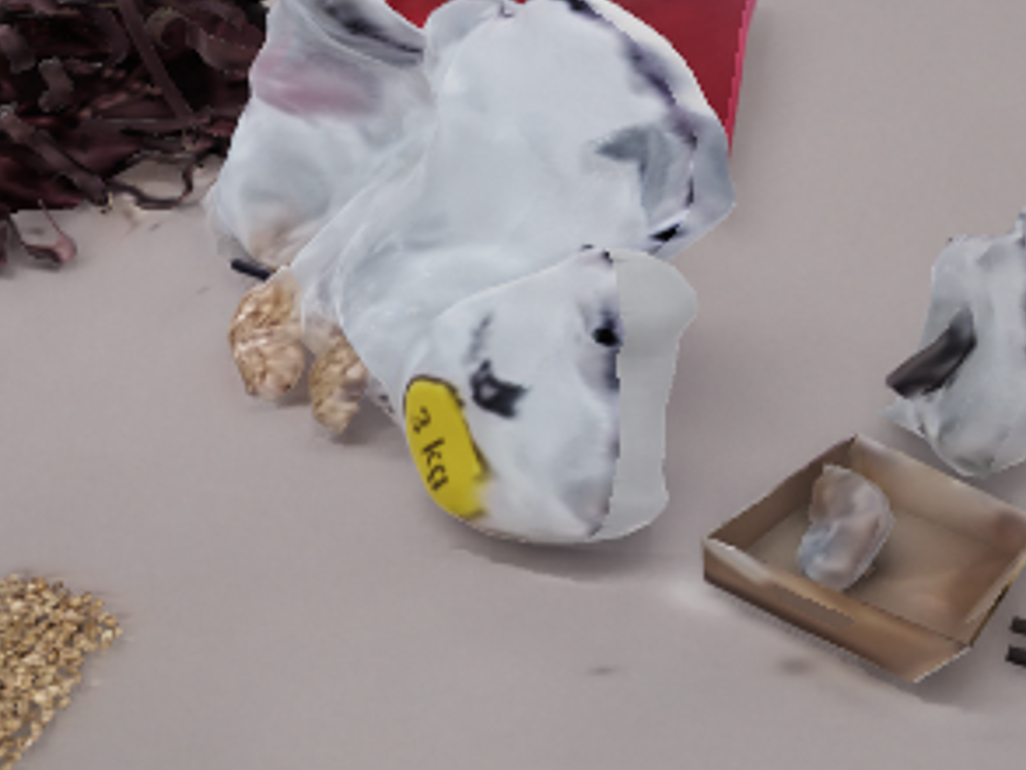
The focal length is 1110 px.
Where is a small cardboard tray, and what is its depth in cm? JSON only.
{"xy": [947, 554], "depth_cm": 75.2}
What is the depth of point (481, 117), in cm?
77.1
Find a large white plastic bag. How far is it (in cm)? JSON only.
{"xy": [376, 145], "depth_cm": 93.6}
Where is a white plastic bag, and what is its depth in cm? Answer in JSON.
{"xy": [590, 372], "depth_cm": 70.3}
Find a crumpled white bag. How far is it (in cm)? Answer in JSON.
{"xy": [999, 400], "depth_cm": 74.7}
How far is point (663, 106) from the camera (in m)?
0.736
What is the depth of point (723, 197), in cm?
74.2
